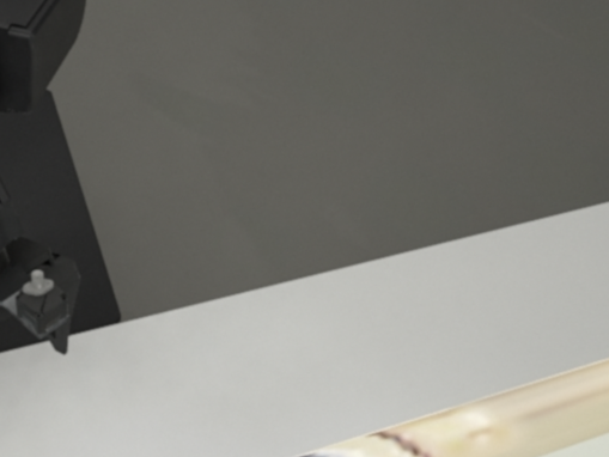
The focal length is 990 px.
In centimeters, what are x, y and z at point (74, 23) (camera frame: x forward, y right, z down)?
(90.4, -21.5, -19.2)

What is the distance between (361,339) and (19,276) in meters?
0.383

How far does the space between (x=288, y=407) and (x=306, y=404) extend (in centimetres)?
1.7

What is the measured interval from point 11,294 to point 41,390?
0.214m

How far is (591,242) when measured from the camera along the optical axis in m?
1.107

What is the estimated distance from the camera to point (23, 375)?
2.806 feet

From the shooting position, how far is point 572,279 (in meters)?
1.068

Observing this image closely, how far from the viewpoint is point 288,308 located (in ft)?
3.159

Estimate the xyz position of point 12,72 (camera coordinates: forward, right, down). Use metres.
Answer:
(0.798, -0.241, -0.128)

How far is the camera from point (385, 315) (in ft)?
3.229

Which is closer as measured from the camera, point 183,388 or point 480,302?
point 183,388

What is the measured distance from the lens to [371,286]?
100.2cm

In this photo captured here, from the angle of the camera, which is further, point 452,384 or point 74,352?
point 452,384

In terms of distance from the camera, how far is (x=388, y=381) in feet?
3.080

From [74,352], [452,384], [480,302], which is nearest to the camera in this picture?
[74,352]

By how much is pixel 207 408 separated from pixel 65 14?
370 millimetres

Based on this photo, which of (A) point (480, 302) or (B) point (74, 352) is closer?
(B) point (74, 352)

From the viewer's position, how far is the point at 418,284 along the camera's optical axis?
40.04 inches

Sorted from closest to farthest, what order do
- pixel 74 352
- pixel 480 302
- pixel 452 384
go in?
pixel 74 352 → pixel 452 384 → pixel 480 302

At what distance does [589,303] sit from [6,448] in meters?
0.594

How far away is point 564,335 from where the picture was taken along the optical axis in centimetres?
101.9

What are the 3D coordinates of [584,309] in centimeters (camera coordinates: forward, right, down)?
(104.6, 28.3, 8.1)

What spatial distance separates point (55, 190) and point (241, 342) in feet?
2.540
